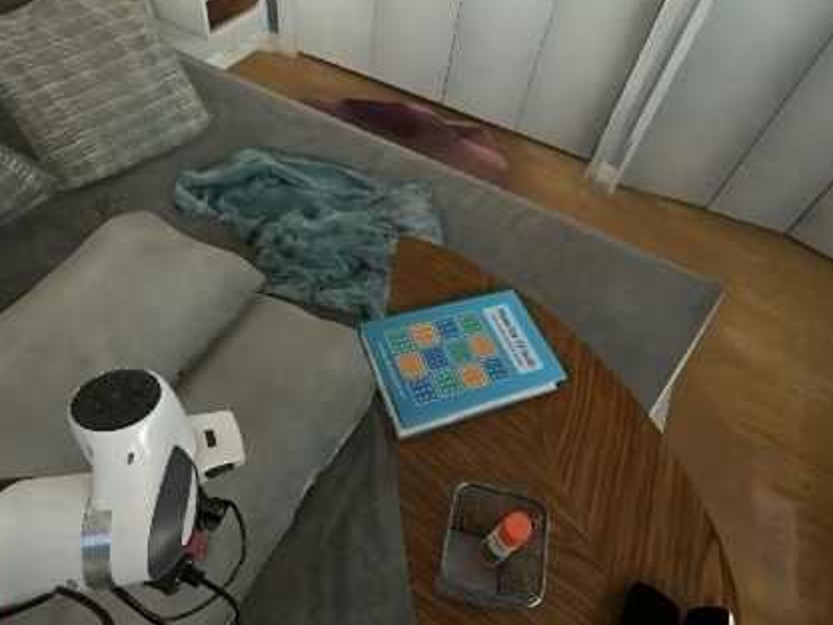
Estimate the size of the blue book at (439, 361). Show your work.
Physical size ≈ 23.8 cm
Edge pixels: (376, 383), (537, 329)
Apparent size = √((537 − 376)² + (383 − 329)²) = 170 px
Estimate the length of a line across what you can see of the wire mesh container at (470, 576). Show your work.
Physical size ≈ 11.2 cm
Edge pixels: (485, 606), (507, 489)
Apparent size = √((507 − 485)² + (606 − 489)²) = 119 px
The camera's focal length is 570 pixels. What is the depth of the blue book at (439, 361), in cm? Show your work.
Depth = focal length × physical size / apparent size = 570 × 23.8 / 170 = 79.8 cm
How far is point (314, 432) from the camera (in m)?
1.009
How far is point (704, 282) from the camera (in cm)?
168.3
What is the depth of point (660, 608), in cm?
63.2
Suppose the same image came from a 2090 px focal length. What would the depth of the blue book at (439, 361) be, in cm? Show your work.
Depth = focal length × physical size / apparent size = 2090 × 23.8 / 170 = 292.6 cm
